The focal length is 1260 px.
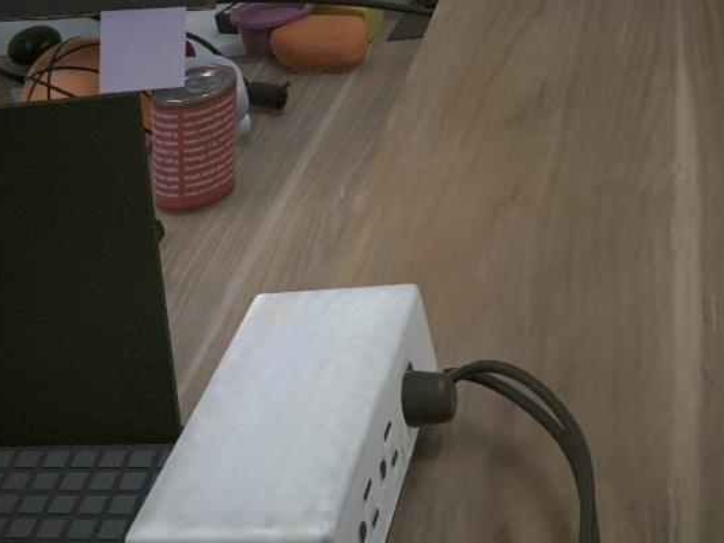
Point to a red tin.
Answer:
[178,182]

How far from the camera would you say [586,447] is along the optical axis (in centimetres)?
41.8

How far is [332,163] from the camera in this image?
102.7cm

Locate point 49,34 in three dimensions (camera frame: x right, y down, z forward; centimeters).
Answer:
(-33.6, -25.5, 135.8)

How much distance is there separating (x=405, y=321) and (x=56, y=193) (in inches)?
11.48

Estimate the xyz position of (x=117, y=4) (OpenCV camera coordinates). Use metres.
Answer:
(-0.190, -0.208, 0.981)

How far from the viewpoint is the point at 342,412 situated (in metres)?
0.43

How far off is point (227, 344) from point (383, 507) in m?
0.40

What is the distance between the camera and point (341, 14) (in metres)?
1.25

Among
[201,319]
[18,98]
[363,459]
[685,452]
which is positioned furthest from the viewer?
[18,98]

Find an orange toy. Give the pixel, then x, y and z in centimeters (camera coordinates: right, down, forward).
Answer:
[290,46], at (-6.9, -21.4, 119.8)

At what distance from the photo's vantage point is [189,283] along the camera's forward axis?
2.954 feet

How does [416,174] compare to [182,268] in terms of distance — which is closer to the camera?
[416,174]

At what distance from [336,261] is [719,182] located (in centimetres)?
19.2

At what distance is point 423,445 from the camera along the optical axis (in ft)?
1.59

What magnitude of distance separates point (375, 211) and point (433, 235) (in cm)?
4.6

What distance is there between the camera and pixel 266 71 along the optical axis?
48.54 inches

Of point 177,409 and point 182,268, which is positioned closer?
point 177,409

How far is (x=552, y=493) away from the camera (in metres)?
0.45
